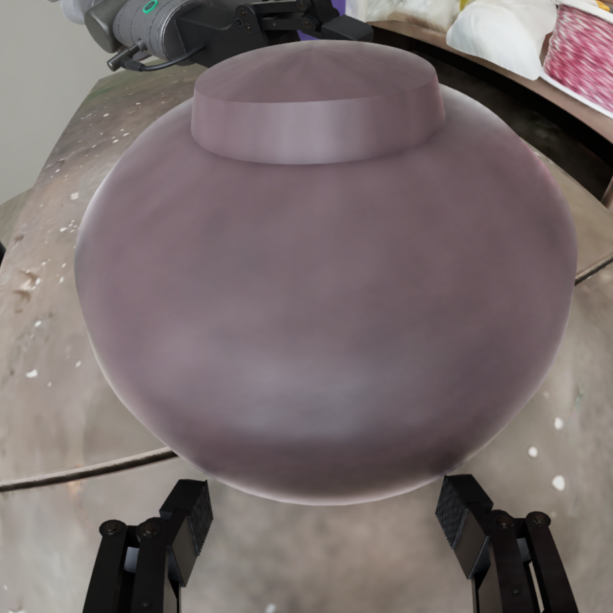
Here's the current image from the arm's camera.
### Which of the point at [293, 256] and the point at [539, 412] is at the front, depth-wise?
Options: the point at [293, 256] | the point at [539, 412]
the point at [293, 256]

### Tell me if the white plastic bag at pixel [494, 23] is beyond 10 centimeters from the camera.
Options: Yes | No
Yes

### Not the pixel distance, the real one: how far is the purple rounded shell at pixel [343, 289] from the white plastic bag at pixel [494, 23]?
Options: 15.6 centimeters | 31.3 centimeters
31.3 centimeters

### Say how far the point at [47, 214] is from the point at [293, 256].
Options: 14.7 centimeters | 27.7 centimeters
27.7 centimeters

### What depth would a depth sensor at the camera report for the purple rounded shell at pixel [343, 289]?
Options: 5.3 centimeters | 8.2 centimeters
5.3 centimeters

